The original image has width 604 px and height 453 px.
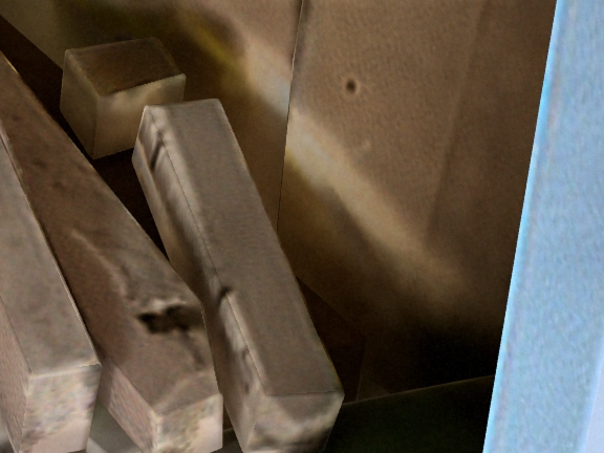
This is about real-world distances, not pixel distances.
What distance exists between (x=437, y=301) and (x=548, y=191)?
24.8 cm

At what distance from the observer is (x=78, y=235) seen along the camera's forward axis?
1.455ft

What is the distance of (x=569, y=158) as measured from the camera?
20.0cm

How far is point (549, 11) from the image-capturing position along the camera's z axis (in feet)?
1.294

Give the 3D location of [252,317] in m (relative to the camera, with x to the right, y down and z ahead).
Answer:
(-0.011, 0.021, 0.420)

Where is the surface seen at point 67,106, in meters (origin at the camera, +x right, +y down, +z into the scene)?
(-0.065, -0.033, 0.509)

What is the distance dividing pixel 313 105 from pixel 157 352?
0.285 ft

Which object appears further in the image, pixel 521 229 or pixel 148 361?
pixel 148 361

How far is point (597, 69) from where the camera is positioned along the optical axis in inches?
7.53

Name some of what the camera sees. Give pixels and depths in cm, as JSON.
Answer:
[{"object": "brown wooden block", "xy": [131, 67], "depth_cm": 50.1}]

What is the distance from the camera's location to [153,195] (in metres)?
0.480

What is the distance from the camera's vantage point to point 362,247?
468 mm

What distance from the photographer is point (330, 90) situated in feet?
1.502

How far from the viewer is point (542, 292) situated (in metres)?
0.212

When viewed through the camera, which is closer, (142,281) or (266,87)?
(142,281)

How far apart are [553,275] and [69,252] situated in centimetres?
24.4

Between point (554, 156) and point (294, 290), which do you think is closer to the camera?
point (554, 156)

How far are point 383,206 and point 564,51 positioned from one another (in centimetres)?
26.3
